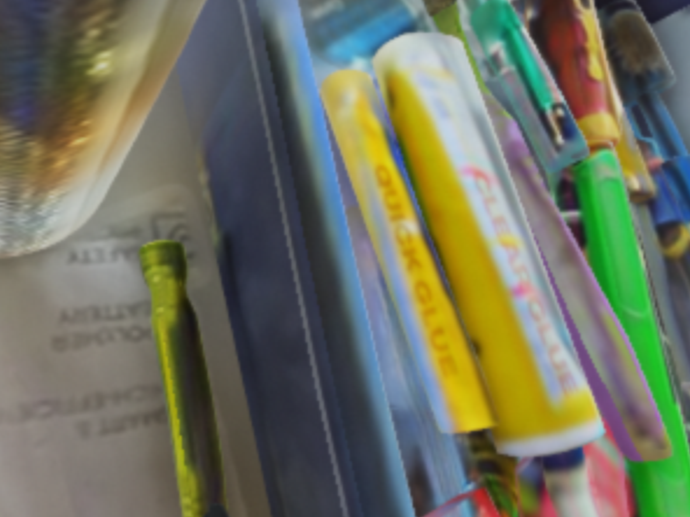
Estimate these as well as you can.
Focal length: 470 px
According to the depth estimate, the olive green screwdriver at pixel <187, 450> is 102 mm from the camera.
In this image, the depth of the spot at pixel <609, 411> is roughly 176 mm.
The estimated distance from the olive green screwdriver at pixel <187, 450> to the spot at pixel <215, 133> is 84 mm.
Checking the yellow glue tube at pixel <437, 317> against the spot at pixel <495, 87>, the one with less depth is the yellow glue tube at pixel <437, 317>.
